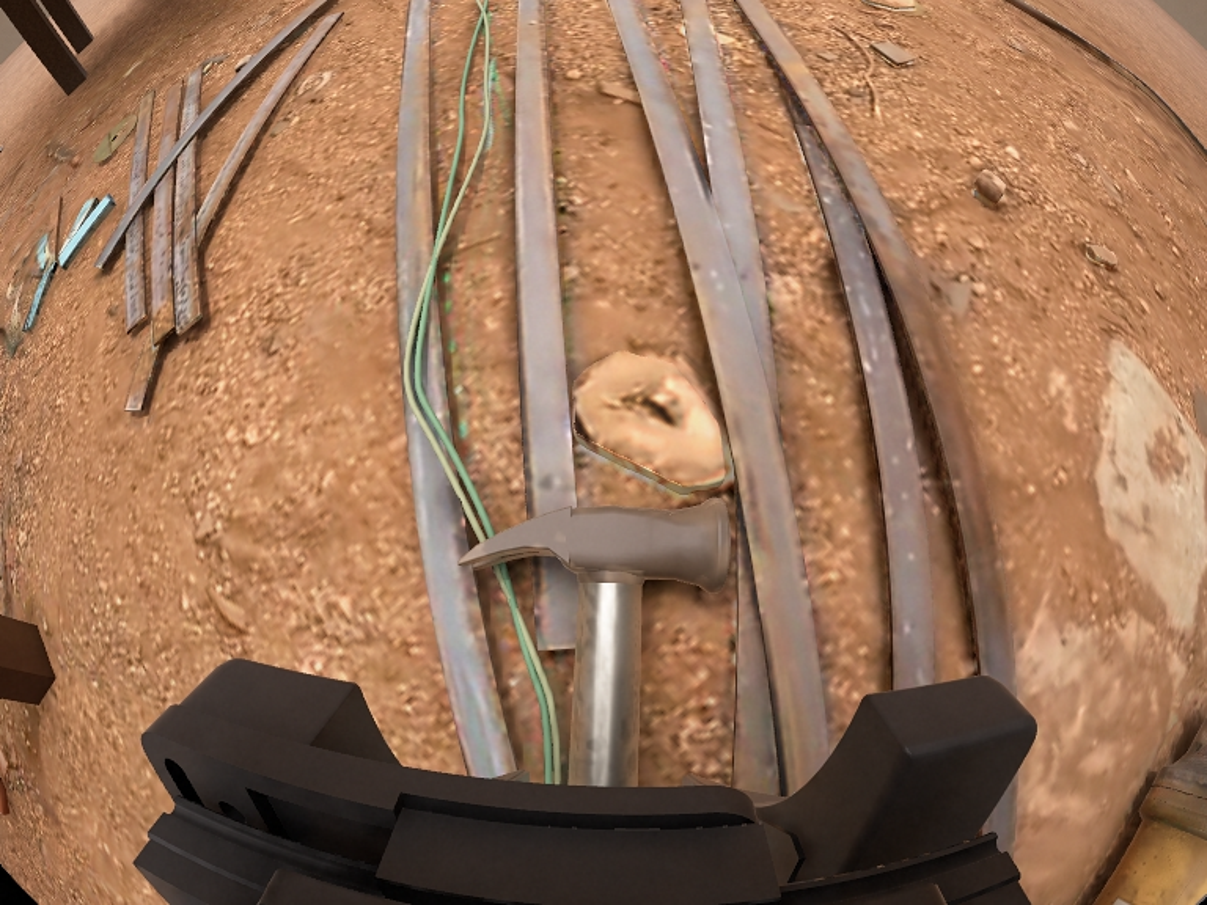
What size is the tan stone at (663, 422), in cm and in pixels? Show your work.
Actual size ≈ 6.0 cm
Edges: (575, 380), (722, 451)
Apparent size = √((722 − 575)² + (451 − 380)²) = 163 px
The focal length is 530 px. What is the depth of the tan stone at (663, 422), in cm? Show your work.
Distance from the camera = focal length × actual size ÷ apparent size = 530 × 6.0 ÷ 163 = 19.5 cm
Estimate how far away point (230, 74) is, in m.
0.300
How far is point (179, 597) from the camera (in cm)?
18.7
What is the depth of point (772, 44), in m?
0.252
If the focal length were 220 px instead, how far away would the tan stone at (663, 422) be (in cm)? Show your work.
Distance from the camera = focal length × actual size ÷ apparent size = 220 × 6.0 ÷ 163 = 8.1 cm
